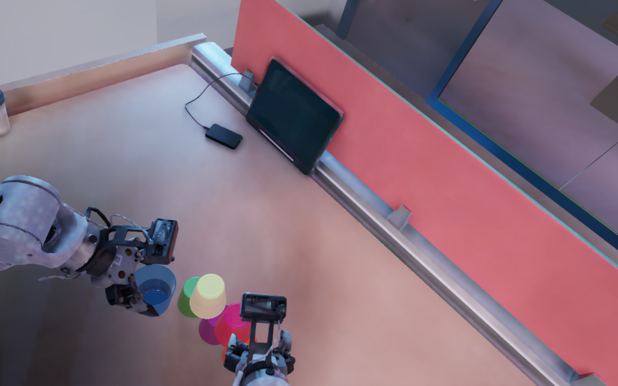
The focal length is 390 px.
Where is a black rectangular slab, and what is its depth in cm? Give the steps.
Pixel: (222, 138)
Edges: (202, 126), (239, 143)
Size in pixels = √((239 - 202)² + (143 - 126)²) = 41 px
Real size ≈ 13.1 cm
Distance from the camera = focal length × real size / size in pixels = 390 × 13.1 / 41 = 124.6 cm
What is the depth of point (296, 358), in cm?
92.2
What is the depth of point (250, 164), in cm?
124.2
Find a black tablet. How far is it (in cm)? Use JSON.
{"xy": [300, 112], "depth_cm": 120.9}
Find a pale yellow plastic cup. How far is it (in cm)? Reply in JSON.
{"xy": [209, 299], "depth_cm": 78.4}
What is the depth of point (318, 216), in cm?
119.2
